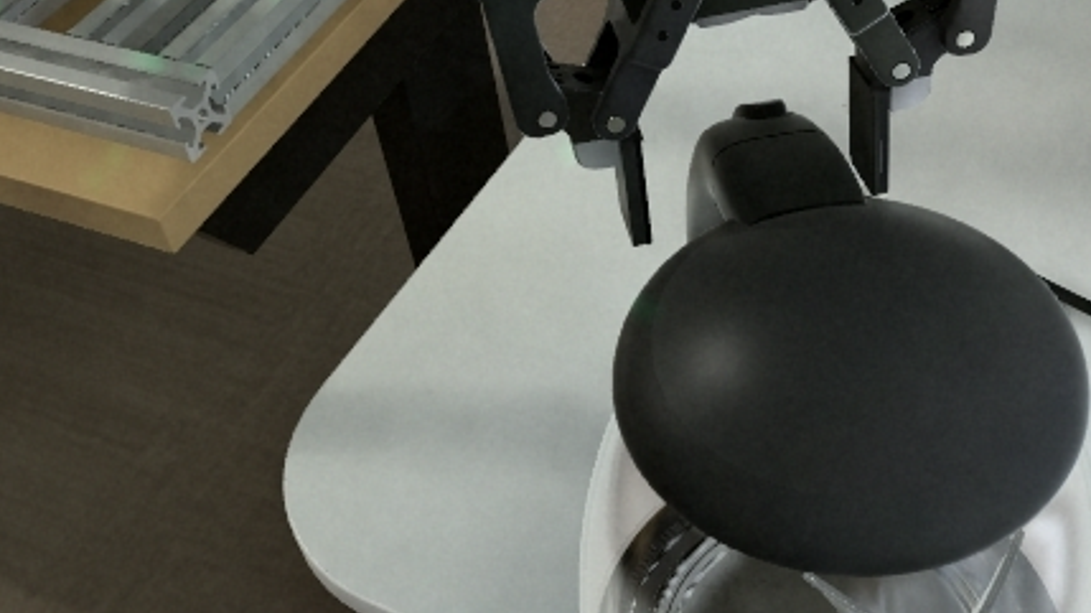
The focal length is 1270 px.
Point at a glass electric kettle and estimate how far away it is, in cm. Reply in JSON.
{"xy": [761, 484], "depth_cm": 27.4}
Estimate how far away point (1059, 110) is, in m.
0.672
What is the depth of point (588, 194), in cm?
64.9
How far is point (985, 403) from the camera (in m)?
0.277
